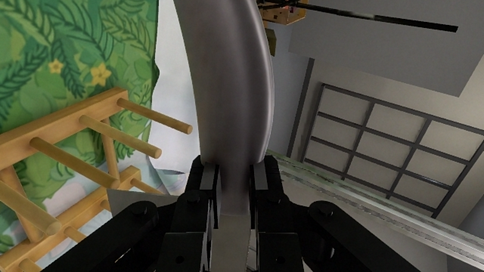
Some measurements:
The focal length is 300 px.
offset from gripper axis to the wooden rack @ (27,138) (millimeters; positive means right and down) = -169, 32
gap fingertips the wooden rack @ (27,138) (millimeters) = 192
